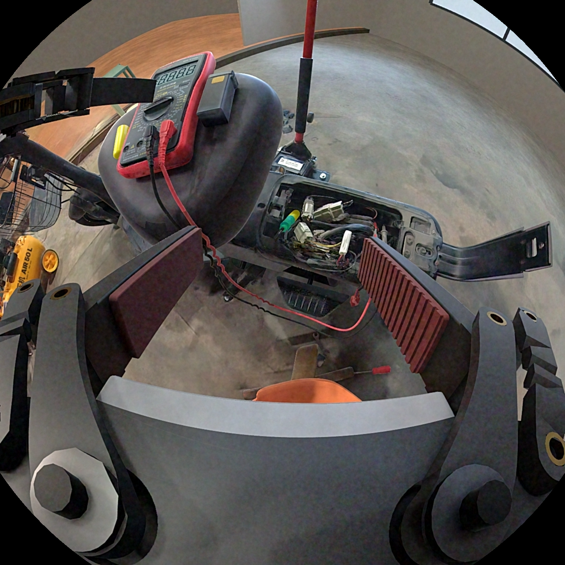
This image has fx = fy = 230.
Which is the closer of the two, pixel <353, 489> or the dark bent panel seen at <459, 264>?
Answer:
pixel <353, 489>
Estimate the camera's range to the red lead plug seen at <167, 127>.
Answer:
15.7cm
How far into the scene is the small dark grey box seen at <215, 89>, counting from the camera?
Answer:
17.5cm
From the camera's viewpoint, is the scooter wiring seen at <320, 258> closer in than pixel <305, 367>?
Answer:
yep
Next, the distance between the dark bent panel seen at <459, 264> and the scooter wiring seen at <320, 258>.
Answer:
24.5cm
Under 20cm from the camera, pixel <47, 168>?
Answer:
nope
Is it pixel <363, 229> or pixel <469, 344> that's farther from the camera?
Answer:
pixel <363, 229>
